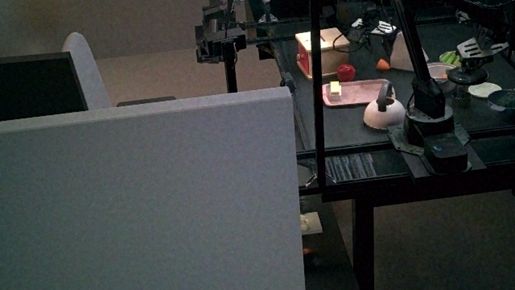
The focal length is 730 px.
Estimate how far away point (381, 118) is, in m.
2.073
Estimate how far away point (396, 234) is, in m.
2.899
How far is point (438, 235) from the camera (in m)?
2.867
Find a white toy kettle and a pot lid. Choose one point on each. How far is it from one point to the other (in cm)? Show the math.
White toy kettle: at (385, 108), depth ≈ 206.2 cm
Pot lid: at (470, 76), depth ≈ 207.6 cm
Gap across the image ≈ 26.0 cm
Depth gap = 207.6 − 206.2 = 1.4 cm
Straight-line distance = √(gap across the image² + depth gap²) = √(26.0² + 1.4²) = 26.0 cm
